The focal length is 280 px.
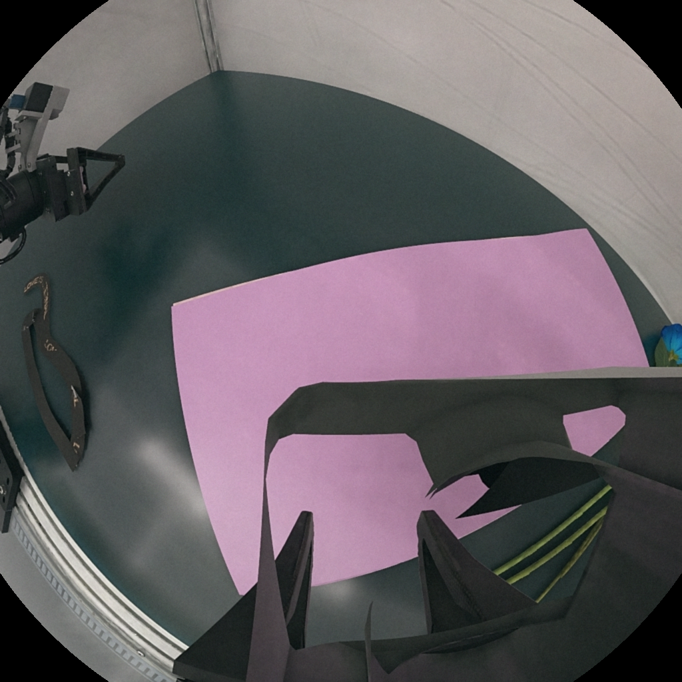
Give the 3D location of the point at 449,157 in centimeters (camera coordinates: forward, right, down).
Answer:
(30.5, 14.4, -24.5)

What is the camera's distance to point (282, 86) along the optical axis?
356mm

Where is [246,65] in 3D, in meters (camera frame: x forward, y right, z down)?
(0.394, -0.209, -0.612)

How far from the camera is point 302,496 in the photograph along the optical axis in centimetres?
18.0

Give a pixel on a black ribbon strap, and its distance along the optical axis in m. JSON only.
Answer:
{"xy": [54, 353], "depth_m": 0.195}

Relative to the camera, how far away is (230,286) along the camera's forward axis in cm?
22.9

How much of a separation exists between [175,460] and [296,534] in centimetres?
15.4

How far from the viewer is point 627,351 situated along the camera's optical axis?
234 mm

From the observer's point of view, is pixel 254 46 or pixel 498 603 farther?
pixel 254 46

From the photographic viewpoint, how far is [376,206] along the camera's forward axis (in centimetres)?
26.5

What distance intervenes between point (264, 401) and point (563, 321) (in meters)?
0.301

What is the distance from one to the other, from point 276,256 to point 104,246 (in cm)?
22.1

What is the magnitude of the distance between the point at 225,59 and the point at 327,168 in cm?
53.7

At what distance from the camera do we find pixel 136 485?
0.565 ft

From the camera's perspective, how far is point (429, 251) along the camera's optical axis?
24.8cm

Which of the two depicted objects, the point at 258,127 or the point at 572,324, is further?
the point at 258,127

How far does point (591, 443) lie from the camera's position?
199 mm

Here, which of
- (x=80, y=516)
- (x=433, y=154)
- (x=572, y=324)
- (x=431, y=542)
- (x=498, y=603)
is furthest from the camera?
(x=433, y=154)
